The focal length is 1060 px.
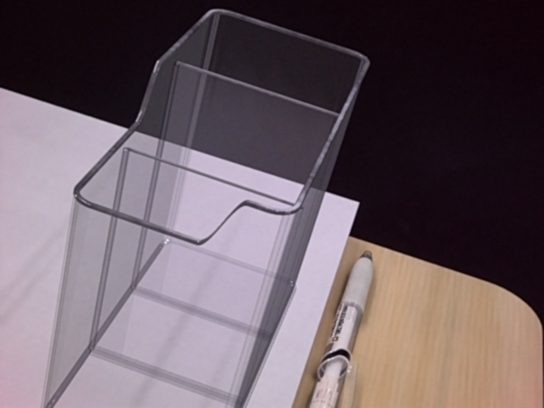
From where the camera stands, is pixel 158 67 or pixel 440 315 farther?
pixel 440 315

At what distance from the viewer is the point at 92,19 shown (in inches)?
58.57

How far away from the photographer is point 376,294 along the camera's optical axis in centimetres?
47.6

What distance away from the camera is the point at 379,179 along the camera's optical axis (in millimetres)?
1468

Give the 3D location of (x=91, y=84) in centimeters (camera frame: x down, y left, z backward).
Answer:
(-17.2, 26.0, -153.1)

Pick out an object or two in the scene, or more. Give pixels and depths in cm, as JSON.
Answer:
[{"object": "white pen", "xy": [339, 347], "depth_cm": 41.7}]

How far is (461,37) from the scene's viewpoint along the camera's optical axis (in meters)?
1.361

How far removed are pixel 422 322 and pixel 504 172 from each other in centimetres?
99.5

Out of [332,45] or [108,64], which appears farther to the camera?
[108,64]

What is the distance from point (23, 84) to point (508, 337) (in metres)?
1.219

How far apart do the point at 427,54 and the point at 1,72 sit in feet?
2.069

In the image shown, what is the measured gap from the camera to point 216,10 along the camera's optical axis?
384 mm

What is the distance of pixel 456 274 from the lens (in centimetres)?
50.7

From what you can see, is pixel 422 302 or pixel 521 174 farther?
pixel 521 174

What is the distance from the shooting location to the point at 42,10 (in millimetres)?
1511

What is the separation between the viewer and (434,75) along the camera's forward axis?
1.389m

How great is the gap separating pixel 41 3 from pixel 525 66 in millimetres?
676

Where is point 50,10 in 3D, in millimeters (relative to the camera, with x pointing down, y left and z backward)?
(-274, 315, -1508)
